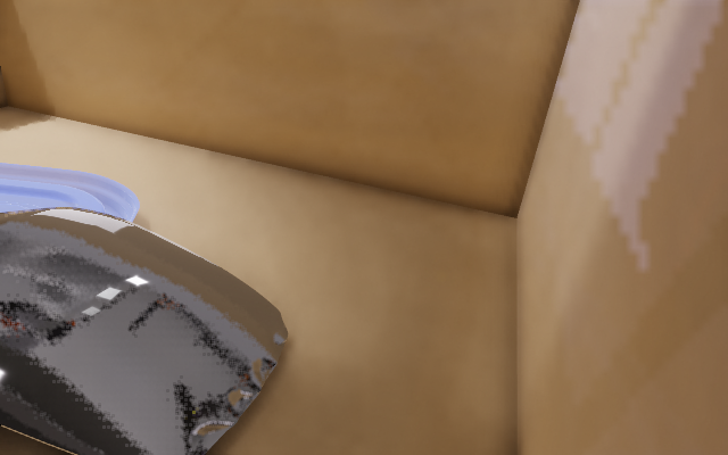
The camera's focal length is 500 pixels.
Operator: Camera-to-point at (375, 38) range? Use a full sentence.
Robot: Measured from the camera, the point at (375, 38) is 0.221 metres away.
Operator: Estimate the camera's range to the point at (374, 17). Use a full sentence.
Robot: Seen from the camera, the point at (374, 17) lies at a depth of 0.218 metres.
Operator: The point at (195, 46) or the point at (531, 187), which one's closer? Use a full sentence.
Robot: Of the point at (195, 46) and the point at (531, 187), the one nearer the lens is the point at (531, 187).
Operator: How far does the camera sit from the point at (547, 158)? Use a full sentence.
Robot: Relative to the camera, the point at (547, 158) sits at a depth of 0.179 metres.
